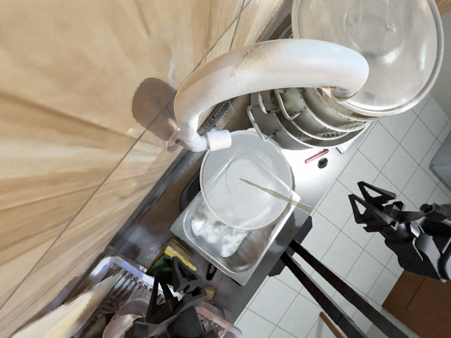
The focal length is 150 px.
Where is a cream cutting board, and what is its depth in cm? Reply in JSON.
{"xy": [61, 325], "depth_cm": 34.9}
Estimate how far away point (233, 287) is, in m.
0.590
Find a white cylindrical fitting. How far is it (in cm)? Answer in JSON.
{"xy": [223, 141], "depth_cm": 28.4}
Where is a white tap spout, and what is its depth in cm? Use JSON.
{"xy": [303, 55], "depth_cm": 7.4}
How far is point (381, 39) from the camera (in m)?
0.342
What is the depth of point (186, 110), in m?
0.107
